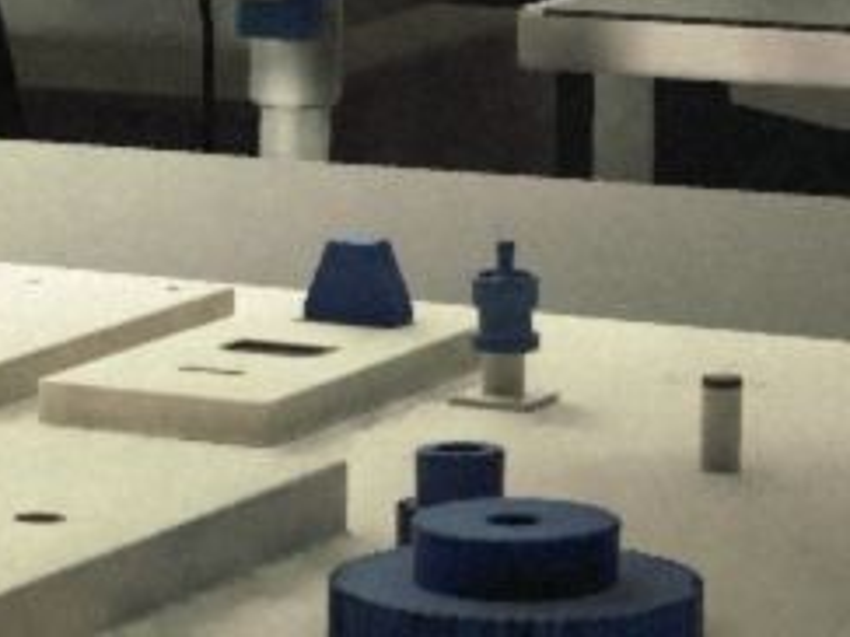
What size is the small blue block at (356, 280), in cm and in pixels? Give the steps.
Actual span ≈ 1.9 cm
Endpoints: (315, 276), (405, 285)
Apparent span = √((405 − 315)² + (285 − 276)²) = 90 px
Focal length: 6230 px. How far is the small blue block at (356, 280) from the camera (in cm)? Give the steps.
Distance from the camera = focal length × actual span / apparent span = 6230 × 1.9 / 90 = 131.5 cm
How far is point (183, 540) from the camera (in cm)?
105.4
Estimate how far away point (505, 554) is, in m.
1.011
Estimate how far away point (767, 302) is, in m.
1.398
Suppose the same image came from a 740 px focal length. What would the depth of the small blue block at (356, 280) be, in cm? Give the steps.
Distance from the camera = focal length × actual span / apparent span = 740 × 1.9 / 90 = 15.6 cm
